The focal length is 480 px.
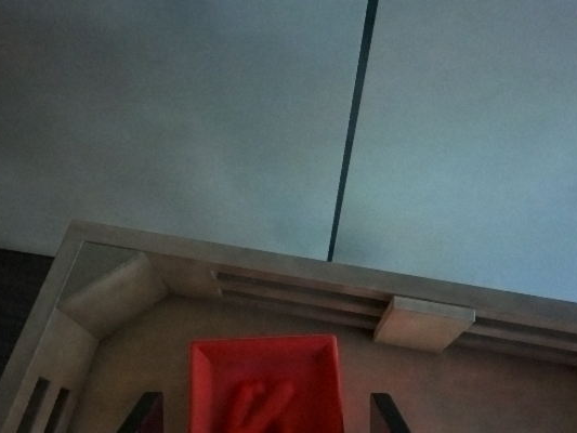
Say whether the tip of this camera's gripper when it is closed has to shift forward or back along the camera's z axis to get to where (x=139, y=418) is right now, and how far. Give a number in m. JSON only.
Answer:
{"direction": "back", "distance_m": 0.033}

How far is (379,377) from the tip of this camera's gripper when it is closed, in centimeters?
6.2

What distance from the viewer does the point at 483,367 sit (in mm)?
220

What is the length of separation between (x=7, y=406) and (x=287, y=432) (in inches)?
3.88

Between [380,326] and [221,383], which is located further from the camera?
[380,326]

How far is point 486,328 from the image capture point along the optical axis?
20.0 cm

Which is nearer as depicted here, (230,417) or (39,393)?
(230,417)

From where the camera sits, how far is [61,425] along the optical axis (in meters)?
0.202

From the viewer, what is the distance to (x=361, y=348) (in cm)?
22.5

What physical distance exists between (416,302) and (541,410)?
0.278 ft

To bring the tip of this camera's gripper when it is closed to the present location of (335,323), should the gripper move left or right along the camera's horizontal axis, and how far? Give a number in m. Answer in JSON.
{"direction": "right", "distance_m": 0.030}

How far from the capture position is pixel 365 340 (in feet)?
0.743

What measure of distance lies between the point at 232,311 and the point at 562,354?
0.492 ft

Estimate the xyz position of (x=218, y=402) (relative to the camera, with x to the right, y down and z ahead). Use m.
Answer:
(-0.025, 0.065, 0.167)

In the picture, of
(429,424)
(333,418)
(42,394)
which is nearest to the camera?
(333,418)

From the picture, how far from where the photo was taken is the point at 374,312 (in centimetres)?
20.8

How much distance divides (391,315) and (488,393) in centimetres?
6.6

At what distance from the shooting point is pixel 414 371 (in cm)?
21.9

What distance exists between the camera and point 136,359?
0.728 feet

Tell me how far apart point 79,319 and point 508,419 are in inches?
7.45

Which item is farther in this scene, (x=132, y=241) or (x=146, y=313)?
(x=146, y=313)

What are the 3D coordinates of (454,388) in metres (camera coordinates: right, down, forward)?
(0.074, 0.077, 0.216)

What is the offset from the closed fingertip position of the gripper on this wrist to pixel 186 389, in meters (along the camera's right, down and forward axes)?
(-0.038, 0.005, 0.035)

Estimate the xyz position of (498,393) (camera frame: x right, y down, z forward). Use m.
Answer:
(0.093, 0.079, 0.215)

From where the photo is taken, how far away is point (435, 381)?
0.713ft

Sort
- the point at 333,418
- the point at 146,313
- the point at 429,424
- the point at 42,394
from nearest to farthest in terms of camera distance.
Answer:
the point at 333,418 < the point at 42,394 < the point at 429,424 < the point at 146,313

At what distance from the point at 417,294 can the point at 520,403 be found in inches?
3.09
